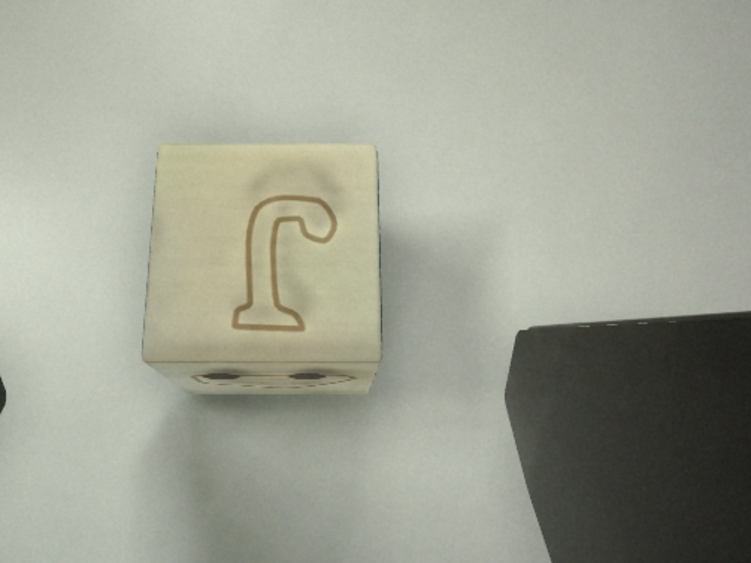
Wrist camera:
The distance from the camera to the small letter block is 0.090m.
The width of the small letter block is 0.029m.
